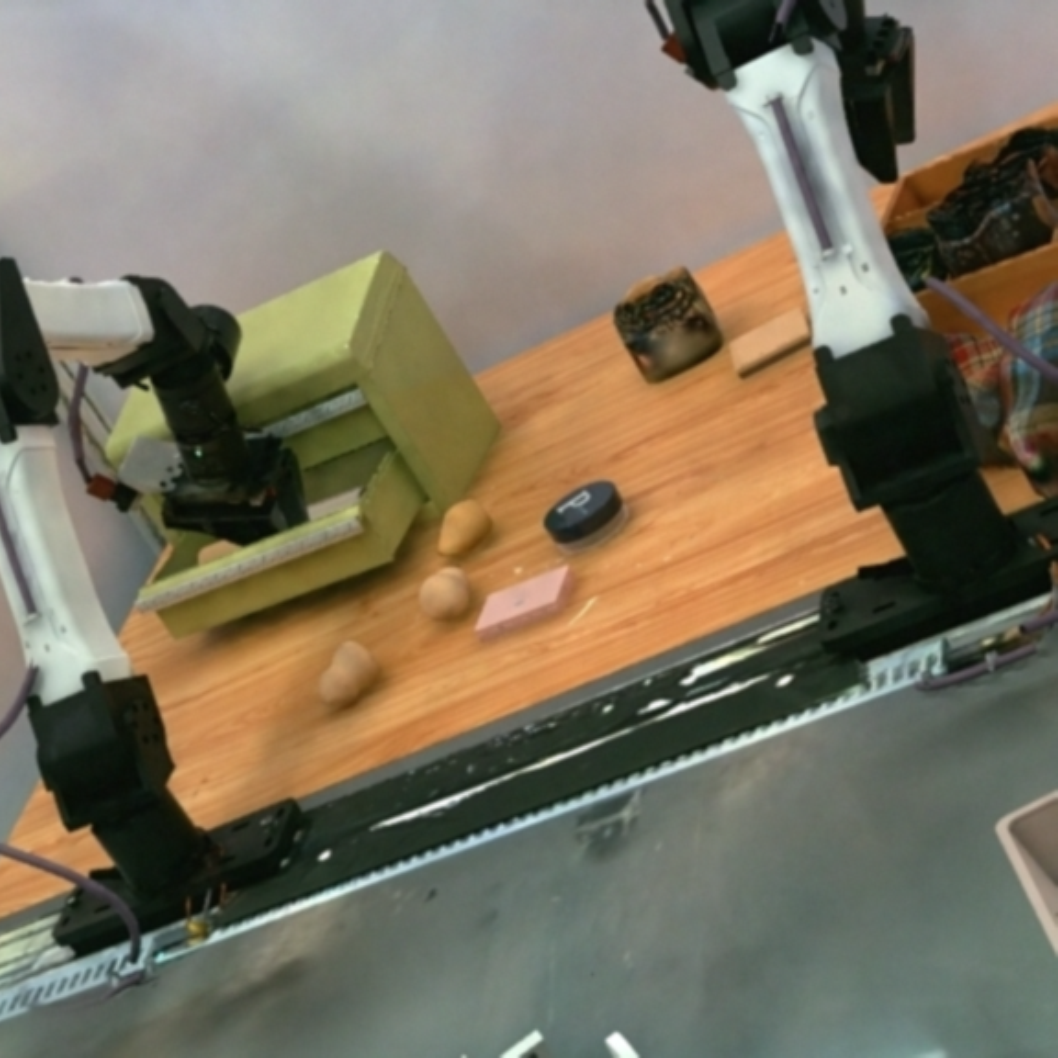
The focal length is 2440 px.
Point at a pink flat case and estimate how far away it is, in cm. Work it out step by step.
Position in the image: (496, 619)
Opposite edges: (477, 622), (572, 585)
Span in the image = √((572 − 477)² + (622 − 585)²) = 102 px
Physical span ≈ 7.8 cm
Depth = focal length × physical span ÷ span in the image = 2440 × 7.8 ÷ 102 = 186.6 cm
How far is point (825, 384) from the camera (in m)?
1.468
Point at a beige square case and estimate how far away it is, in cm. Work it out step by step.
Position in the image: (763, 342)
Opposite edges: (733, 362), (808, 323)
Span in the image = √((808 − 733)² + (362 − 323)²) = 85 px
Physical span ≈ 6.9 cm
Depth = focal length × physical span ÷ span in the image = 2440 × 6.9 ÷ 85 = 198.1 cm
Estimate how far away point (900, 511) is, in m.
1.463
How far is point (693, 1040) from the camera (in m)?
1.268
